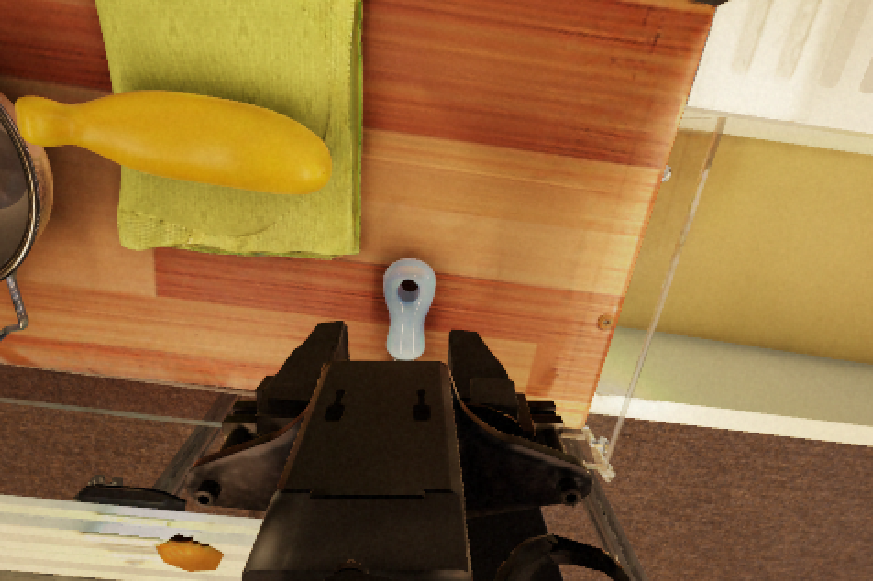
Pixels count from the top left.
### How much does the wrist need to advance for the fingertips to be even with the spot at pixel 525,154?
33 millimetres.

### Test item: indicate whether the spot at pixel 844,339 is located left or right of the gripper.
Right.

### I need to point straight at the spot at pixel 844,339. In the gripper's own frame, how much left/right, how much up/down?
Right by 325 millimetres; down by 65 millimetres.

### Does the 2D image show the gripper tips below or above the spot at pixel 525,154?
Below.

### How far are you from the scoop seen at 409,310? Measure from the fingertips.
18 millimetres.

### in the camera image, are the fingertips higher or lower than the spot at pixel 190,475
Higher.

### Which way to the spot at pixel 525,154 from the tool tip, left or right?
Right.

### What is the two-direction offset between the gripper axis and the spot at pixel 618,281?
Right by 100 millimetres; up by 18 millimetres.

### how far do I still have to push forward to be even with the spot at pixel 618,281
33 millimetres.

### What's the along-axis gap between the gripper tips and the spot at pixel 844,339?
127 millimetres.

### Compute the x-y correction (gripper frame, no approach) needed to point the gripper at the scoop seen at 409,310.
Right by 4 millimetres; up by 12 millimetres.

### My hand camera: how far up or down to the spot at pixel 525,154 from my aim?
Up by 75 millimetres.

